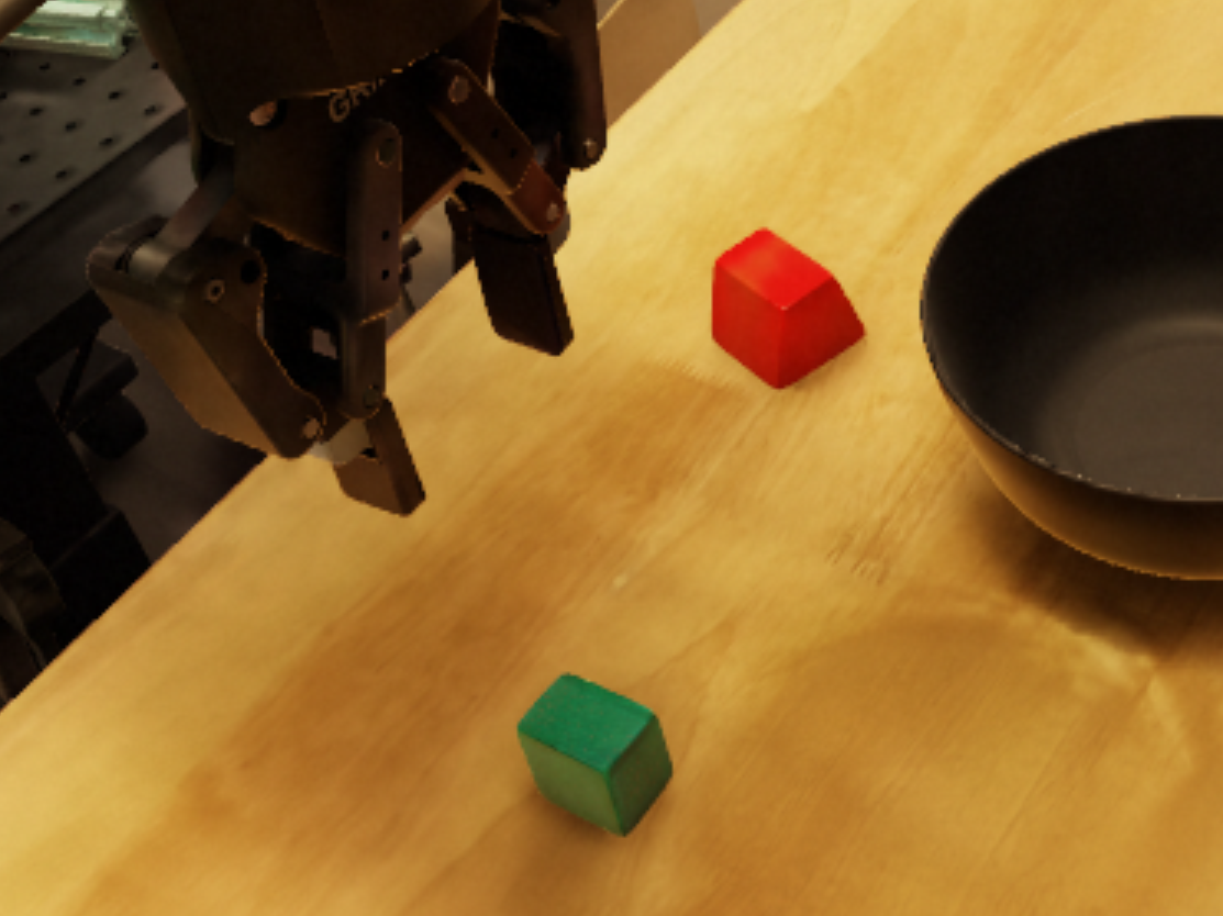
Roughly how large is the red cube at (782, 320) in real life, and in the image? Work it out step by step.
Actual size ≈ 5.0 cm
Edges: (734, 247), (814, 368)
Apparent size = √((814 - 734)² + (368 - 247)²) = 145 px
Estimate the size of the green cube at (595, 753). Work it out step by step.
Actual size ≈ 4.7 cm
Edges: (524, 717), (665, 788)
Apparent size = √((665 - 524)² + (788 - 717)²) = 158 px
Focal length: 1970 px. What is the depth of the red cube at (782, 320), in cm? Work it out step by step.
Distance = focal length · actual size / apparent size = 1970 · 5.0 / 145 = 67.9 cm
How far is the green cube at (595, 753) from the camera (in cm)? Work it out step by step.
Distance = focal length · actual size / apparent size = 1970 · 4.7 / 158 = 58.6 cm
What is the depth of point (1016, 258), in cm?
65.4
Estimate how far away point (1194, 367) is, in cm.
65.7
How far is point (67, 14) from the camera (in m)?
0.898
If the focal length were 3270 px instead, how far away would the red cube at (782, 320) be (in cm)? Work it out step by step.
Distance = focal length · actual size / apparent size = 3270 · 5.0 / 145 = 112.8 cm
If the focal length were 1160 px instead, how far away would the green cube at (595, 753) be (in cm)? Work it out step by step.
Distance = focal length · actual size / apparent size = 1160 · 4.7 / 158 = 34.5 cm
